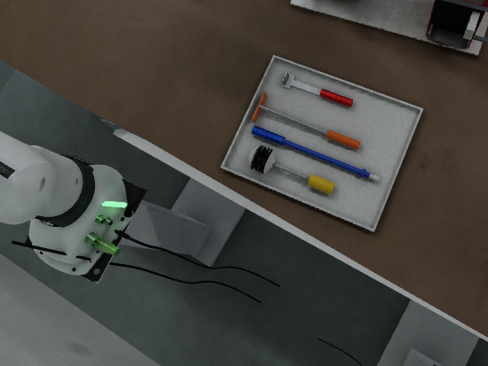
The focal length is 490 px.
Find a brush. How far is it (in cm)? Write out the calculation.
Position in the image: (263, 155)
Endpoints: (249, 154), (333, 188)
Size in pixels = √((333 − 249)² + (188 − 154)²) = 91 px
Real size ≈ 15.5 cm
Depth = focal length × real size / size in pixels = 490 × 15.5 / 91 = 83.5 cm
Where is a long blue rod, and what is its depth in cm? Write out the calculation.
Position in the image: (275, 136)
Endpoints: (252, 129), (378, 179)
Size in pixels = √((378 − 252)² + (179 − 129)²) = 136 px
Real size ≈ 23.9 cm
Depth = focal length × real size / size in pixels = 490 × 23.9 / 136 = 86.1 cm
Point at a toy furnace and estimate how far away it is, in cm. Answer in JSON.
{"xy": [422, 0], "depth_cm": 91.0}
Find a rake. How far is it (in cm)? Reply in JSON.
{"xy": [332, 134], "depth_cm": 85.1}
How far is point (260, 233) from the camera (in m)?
1.601
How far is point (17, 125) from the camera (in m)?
1.797
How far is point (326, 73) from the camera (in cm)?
88.7
